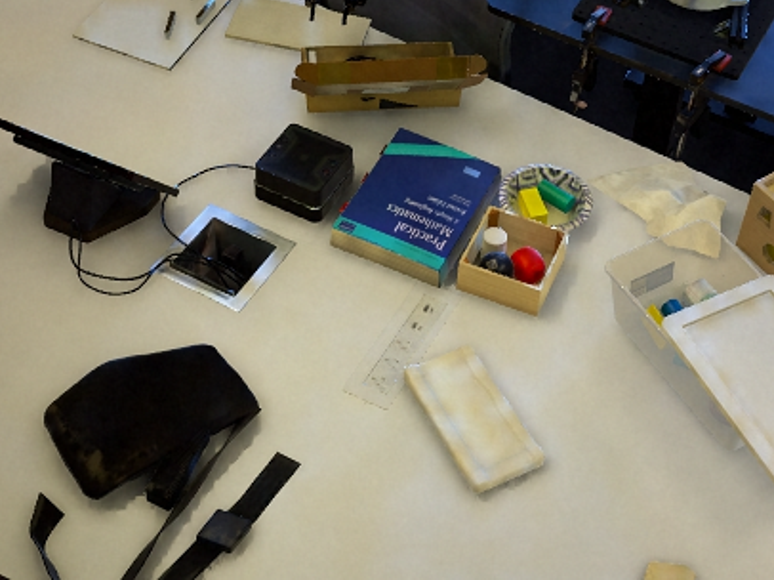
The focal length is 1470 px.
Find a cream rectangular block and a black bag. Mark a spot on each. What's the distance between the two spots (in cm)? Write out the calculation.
Cream rectangular block: at (481, 432), depth: about 205.8 cm
Black bag: at (121, 439), depth: about 195.5 cm
Gap in the image plane: about 47.7 cm
Depth gap = 205.8 - 195.5 = 10.3 cm
Total distance = sqrt(gap in the image plane^2 + depth gap^2) = sqrt(47.7^2 + 10.3^2) = 48.8 cm
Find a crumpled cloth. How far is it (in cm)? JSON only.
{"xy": [664, 207], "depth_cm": 237.9}
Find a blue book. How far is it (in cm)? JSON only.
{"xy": [426, 207], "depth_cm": 230.7}
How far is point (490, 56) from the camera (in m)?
2.821
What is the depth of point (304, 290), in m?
2.225
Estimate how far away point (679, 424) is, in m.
2.122
